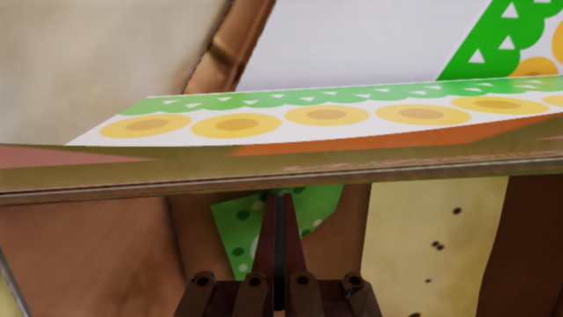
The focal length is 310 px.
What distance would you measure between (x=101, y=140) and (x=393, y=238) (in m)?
0.177

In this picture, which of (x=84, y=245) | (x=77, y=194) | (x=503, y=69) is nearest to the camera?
(x=77, y=194)

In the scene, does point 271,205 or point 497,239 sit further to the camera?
point 497,239

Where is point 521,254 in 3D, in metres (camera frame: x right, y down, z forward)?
(0.176, 0.071, 0.227)

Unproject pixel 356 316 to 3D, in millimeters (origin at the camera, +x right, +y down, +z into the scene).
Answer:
(24, 49, 97)

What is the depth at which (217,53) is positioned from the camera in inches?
8.80

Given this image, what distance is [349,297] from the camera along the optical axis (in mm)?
103

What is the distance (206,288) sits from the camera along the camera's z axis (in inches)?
4.17

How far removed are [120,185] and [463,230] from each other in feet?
0.682

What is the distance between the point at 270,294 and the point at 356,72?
0.458ft

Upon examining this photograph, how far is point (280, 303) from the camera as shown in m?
0.124

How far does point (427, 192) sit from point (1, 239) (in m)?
0.196

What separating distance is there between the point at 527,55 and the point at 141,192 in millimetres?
225

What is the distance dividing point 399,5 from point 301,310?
168mm

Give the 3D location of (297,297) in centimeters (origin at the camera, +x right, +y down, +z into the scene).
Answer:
(0.5, 4.6, 10.3)

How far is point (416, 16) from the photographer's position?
7.07 inches

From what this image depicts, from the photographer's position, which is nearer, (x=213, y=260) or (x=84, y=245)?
(x=84, y=245)

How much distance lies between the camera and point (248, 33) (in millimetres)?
220

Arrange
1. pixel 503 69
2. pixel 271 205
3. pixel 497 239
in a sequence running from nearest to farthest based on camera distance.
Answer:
pixel 271 205 < pixel 503 69 < pixel 497 239

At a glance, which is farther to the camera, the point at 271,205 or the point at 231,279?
the point at 231,279

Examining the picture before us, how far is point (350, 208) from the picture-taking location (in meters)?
0.203

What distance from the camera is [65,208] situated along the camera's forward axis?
3.90 inches

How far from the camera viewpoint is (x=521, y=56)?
0.187 meters
